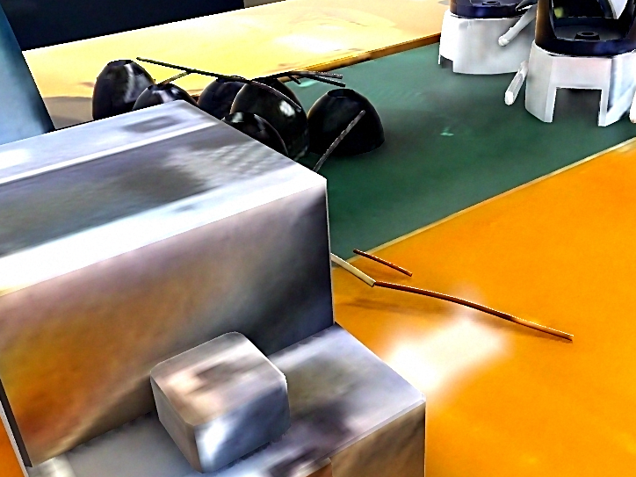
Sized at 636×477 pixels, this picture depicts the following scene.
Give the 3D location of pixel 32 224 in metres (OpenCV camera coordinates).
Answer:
(-0.096, -0.005, 0.235)

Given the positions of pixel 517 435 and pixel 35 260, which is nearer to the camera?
pixel 35 260

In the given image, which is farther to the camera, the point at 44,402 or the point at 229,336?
the point at 229,336

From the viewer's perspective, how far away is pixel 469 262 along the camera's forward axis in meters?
0.450

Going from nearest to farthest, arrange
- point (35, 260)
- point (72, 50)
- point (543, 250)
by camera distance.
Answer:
point (35, 260) < point (543, 250) < point (72, 50)

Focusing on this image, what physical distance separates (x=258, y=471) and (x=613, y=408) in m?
0.193

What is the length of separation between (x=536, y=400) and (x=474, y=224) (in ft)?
0.591

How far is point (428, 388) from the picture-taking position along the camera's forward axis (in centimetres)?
34.9

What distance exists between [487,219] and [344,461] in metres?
0.307

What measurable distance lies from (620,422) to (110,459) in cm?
22.7

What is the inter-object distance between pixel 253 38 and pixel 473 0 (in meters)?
0.333

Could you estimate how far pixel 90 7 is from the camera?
1792 millimetres

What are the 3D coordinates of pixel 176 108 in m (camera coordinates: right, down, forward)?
(-0.068, -0.062, 0.331)

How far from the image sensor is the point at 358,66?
0.913 m

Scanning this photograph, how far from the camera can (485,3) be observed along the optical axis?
0.852 meters

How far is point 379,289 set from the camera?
42.9 centimetres

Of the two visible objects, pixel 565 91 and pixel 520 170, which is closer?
pixel 520 170

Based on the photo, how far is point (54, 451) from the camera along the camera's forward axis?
228 mm

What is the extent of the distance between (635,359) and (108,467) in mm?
267

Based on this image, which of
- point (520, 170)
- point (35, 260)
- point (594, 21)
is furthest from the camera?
point (594, 21)

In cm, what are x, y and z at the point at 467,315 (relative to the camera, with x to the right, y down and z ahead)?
(8.6, 4.4, 40.0)

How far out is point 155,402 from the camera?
0.775 feet

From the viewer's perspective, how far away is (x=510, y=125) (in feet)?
2.270
